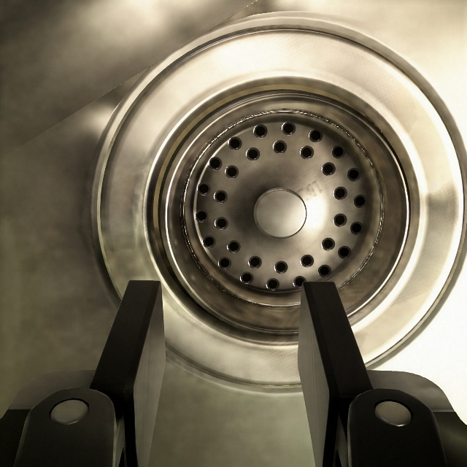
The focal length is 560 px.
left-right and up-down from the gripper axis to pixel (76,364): 53 mm left, 48 mm down.
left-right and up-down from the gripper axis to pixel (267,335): 12 mm right, 40 mm down.
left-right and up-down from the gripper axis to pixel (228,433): 1 mm left, 72 mm down.
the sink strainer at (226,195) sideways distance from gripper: 2 mm left.
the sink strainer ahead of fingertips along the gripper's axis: 87 mm.
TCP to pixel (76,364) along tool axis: 51 mm.
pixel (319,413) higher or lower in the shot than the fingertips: Lower.
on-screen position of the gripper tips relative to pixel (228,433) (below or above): Above.
